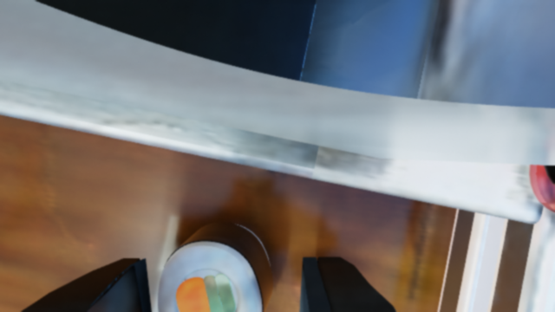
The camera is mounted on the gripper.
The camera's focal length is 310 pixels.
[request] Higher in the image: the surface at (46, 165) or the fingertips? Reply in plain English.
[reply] The surface at (46, 165) is higher in the image.
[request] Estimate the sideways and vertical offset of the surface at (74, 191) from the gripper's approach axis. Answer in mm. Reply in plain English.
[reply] To line the gripper up with the surface at (74, 191) in its own frame, it should move 61 millimetres to the left and 26 millimetres up.
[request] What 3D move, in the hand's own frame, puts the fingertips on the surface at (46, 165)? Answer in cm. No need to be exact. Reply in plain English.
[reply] The TCP reaches the surface at (46, 165) after a tool-frame translation of 7 centimetres to the left, 4 centimetres up and 2 centimetres forward.
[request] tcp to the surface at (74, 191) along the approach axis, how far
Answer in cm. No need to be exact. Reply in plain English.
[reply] The along-axis distance from the fingertips to the surface at (74, 191) works out to 2 centimetres.
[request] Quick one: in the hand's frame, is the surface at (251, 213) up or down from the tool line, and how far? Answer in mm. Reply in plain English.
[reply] The TCP, moving up or down in gripper coordinates to center on the surface at (251, 213), needs to go 17 millimetres up.
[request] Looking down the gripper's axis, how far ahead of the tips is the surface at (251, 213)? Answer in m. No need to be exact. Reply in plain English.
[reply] Along the tool axis, the surface at (251, 213) sits beyond the tool tip by 0.02 metres.
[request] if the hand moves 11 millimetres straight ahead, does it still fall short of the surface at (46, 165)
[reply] Yes.
